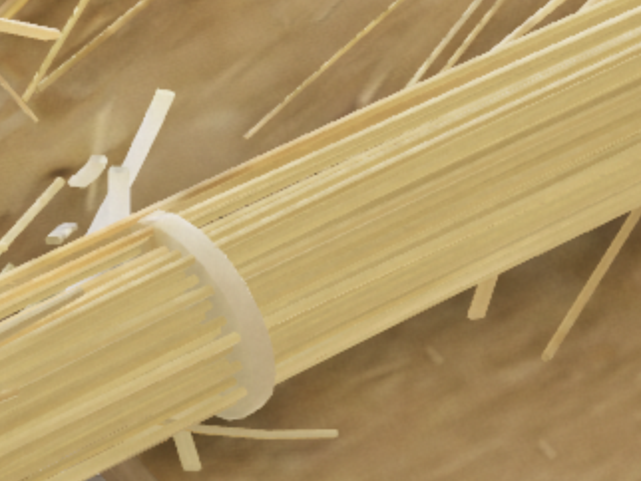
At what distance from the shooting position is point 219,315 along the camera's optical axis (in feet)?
2.35

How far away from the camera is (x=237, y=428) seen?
73.2 cm

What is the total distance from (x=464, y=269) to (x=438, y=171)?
2.2cm

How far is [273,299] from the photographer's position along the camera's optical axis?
71.9 centimetres

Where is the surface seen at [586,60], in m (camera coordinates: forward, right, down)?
(0.754, 0.057, -0.039)

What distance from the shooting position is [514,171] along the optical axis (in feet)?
2.46

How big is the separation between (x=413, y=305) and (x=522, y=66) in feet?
0.19

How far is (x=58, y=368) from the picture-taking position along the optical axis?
27.61 inches

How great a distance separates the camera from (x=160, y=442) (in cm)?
72.2

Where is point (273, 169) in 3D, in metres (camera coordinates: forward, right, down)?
(0.743, -0.010, -0.015)

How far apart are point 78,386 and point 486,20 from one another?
17.1 centimetres

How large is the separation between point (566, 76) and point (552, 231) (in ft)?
0.12

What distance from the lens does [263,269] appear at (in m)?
0.72

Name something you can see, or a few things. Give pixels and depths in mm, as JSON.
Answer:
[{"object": "stick", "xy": [638, 213], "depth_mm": 777}]

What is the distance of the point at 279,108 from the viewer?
2.640 feet
